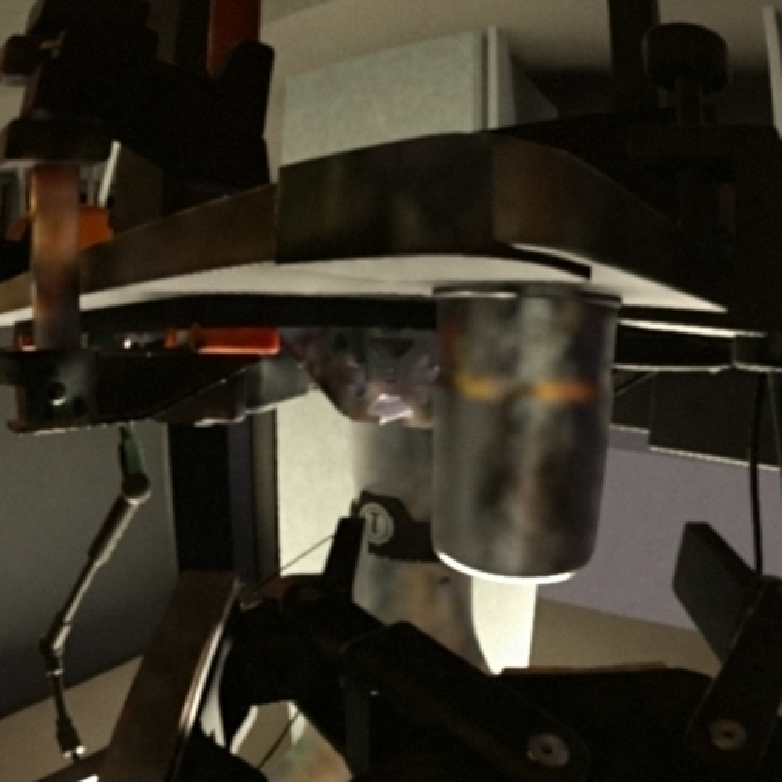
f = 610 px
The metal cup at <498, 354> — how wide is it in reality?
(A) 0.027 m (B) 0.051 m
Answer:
B
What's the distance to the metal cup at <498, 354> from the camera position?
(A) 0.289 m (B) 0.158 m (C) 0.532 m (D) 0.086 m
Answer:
B
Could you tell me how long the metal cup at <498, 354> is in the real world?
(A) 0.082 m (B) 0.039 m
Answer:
A
